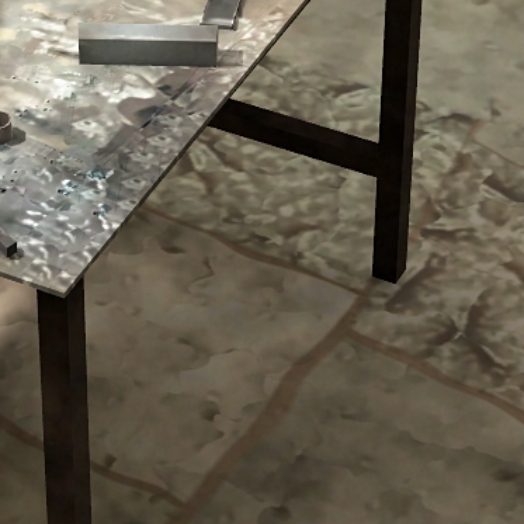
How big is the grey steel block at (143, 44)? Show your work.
Real size: about 17.0 cm
Opposite edges: (78, 43), (217, 46)
Size in the image = sqrt((217 - 78)^2 + (46 - 43)^2) = 139 px
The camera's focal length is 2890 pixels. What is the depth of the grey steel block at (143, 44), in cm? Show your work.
Distance from the camera = focal length * real size / size in the image = 2890 * 17.0 / 139 = 353.5 cm
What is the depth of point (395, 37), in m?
4.169
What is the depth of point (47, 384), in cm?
341.1
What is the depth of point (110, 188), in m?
3.385
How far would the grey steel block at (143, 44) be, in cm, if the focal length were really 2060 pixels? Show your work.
Distance from the camera = focal length * real size / size in the image = 2060 * 17.0 / 139 = 251.9 cm
